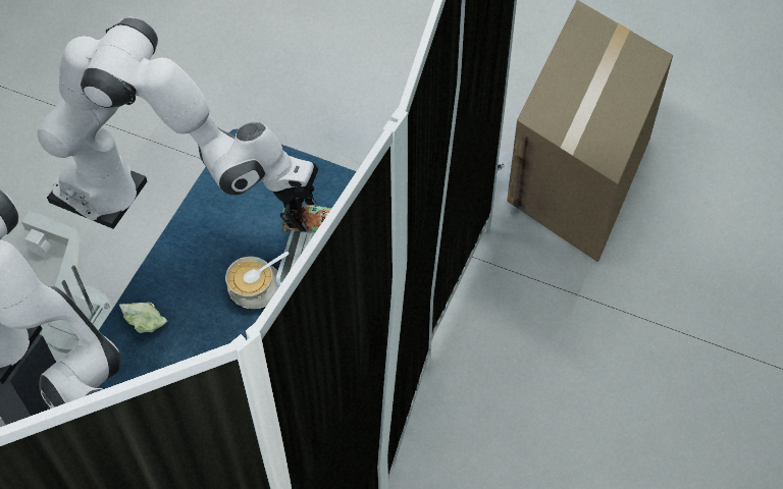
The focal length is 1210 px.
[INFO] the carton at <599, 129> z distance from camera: 12.2 feet
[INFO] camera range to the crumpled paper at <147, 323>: 9.8 feet
